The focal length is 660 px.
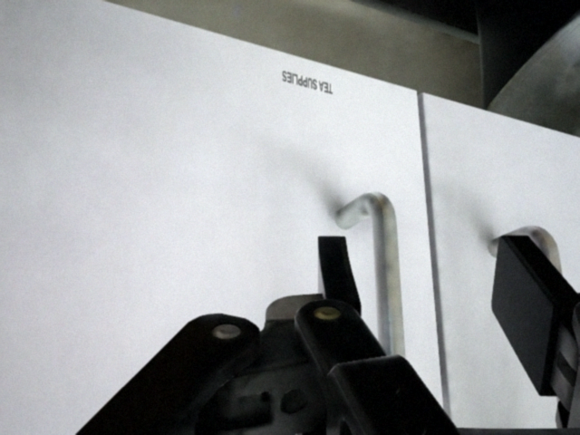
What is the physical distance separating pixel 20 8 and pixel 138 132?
6.3 centimetres

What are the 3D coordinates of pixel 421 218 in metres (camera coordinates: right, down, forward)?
(0.060, 0.001, 0.300)

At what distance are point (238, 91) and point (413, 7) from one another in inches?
23.81

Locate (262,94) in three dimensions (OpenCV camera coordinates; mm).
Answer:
(-12, -53, 283)

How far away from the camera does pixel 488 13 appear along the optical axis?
73.6cm

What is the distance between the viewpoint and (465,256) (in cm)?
30.5

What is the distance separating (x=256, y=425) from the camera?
11.7cm

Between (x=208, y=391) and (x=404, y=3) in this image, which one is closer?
(x=208, y=391)

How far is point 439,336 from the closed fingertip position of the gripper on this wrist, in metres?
0.13

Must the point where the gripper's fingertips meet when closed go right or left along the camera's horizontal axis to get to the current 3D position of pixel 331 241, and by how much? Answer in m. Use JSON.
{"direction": "left", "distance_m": 0.023}

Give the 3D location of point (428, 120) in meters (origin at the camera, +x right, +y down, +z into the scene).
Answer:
(0.068, -0.047, 0.323)

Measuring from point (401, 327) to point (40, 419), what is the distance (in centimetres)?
12.3

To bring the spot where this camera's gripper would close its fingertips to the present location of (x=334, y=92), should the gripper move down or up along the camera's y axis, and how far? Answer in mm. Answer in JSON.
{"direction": "up", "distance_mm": 71}

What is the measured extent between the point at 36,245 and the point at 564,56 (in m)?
0.54

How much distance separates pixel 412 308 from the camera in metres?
0.28

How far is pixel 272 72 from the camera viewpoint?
0.950 feet

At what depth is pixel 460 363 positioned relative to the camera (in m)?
0.28

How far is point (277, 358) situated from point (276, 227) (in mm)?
149

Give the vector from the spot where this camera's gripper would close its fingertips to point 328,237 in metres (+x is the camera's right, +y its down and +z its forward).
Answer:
(-0.023, -0.009, -0.008)

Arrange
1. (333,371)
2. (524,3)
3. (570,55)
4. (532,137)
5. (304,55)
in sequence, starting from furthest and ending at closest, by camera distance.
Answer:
(304,55) > (524,3) > (570,55) > (532,137) > (333,371)

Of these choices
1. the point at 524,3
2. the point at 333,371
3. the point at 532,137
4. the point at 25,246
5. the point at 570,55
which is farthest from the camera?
the point at 524,3

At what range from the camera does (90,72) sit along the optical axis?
25.0 cm

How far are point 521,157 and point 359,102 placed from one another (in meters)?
0.10

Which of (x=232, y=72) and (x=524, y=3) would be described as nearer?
(x=232, y=72)

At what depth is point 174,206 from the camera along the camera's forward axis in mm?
248

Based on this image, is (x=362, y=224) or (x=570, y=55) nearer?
(x=362, y=224)

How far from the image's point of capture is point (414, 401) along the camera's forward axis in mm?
90
